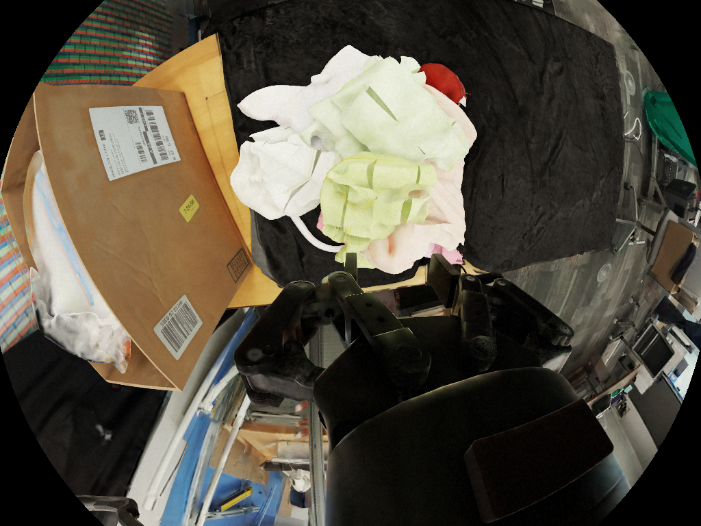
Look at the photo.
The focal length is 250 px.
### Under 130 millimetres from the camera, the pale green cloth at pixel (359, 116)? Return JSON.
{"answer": false}

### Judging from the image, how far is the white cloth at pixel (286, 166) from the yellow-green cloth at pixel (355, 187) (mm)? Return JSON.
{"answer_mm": 140}

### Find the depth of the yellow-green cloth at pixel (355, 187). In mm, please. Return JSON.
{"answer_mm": 227}

